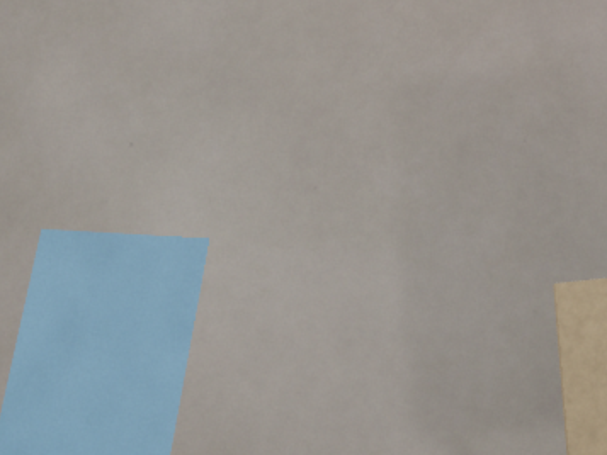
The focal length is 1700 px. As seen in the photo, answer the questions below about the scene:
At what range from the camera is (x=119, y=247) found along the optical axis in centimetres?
286.6

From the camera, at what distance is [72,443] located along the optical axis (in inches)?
108.91

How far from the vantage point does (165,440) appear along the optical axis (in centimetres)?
272.5

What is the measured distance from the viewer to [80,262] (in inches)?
113.23

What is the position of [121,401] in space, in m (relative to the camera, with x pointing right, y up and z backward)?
(-0.291, -0.279, -2.769)

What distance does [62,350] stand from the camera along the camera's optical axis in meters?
2.828

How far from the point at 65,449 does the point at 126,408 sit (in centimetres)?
11.7

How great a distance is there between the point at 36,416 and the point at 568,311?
1198 millimetres

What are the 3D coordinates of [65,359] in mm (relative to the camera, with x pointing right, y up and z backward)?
(-389, -215, -2821)

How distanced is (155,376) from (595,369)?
108.5 cm

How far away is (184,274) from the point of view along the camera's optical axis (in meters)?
2.817

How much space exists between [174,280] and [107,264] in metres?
0.124

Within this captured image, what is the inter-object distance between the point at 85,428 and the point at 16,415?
0.414ft

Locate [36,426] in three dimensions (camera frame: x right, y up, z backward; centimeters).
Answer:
(-43.0, -32.2, -279.3)

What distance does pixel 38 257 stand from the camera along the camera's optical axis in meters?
2.901

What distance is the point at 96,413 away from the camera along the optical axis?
277.3 cm

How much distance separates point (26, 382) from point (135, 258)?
26.7cm

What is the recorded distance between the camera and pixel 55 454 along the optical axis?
108.98 inches
